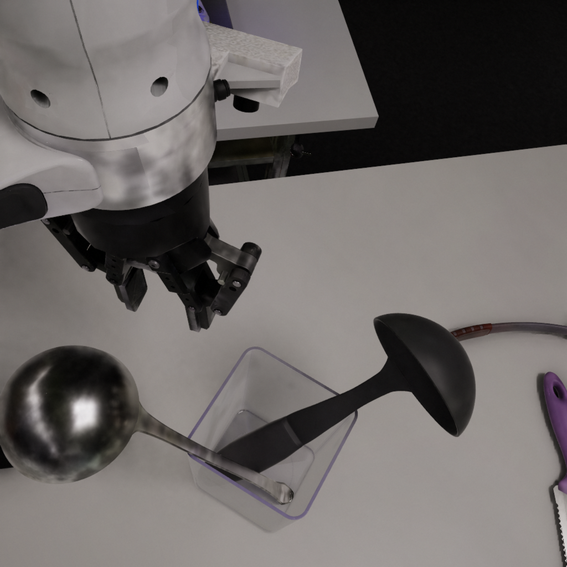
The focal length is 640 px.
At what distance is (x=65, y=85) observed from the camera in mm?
226

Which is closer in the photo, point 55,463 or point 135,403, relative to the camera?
point 55,463

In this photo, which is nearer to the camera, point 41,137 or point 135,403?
point 41,137

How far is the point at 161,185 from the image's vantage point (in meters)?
0.28

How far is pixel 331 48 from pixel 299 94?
0.342ft

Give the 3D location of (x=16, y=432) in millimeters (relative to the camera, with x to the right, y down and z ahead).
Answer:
(-157, 88, 374)

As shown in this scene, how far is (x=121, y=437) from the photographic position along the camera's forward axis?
1.282ft

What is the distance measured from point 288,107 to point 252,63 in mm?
524

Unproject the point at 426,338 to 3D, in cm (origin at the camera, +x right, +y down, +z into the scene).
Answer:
(9.1, 3.5, 40.4)

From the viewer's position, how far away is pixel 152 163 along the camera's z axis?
264 millimetres

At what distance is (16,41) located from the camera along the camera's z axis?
20.8cm

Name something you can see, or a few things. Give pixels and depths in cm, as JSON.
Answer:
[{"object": "black ladle", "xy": [435, 366], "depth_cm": 39.5}, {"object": "silver ladle", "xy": [75, 396], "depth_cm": 37.7}]

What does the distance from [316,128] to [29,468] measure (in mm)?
601

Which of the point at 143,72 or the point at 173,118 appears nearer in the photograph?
the point at 143,72

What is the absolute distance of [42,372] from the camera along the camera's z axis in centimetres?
38.5

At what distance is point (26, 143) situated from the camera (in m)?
0.26

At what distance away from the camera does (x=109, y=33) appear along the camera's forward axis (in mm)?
206
